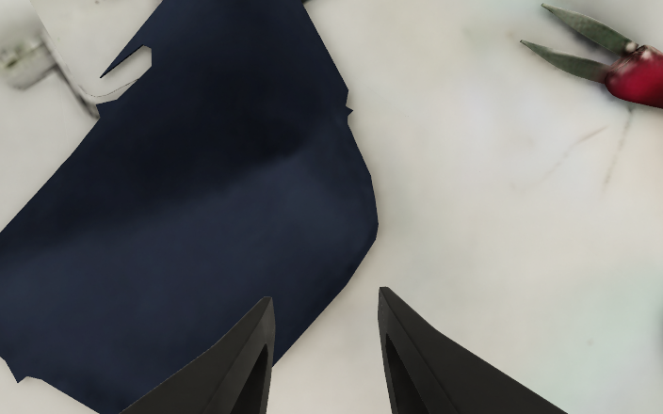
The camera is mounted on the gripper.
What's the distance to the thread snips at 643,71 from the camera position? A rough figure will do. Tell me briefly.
From the viewpoint of this photo, the thread snips at 643,71 is 17 centimetres away.
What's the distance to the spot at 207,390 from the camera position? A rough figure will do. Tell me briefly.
From the viewpoint of this photo, the spot at 207,390 is 6 centimetres away.
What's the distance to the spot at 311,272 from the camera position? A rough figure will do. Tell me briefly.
From the viewpoint of this photo, the spot at 311,272 is 18 centimetres away.
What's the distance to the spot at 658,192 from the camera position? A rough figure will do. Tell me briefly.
From the viewpoint of this photo, the spot at 658,192 is 19 centimetres away.
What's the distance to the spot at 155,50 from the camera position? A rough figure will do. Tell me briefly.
From the viewpoint of this photo, the spot at 155,50 is 18 centimetres away.
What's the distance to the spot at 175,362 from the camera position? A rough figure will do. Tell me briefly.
From the viewpoint of this photo, the spot at 175,362 is 19 centimetres away.
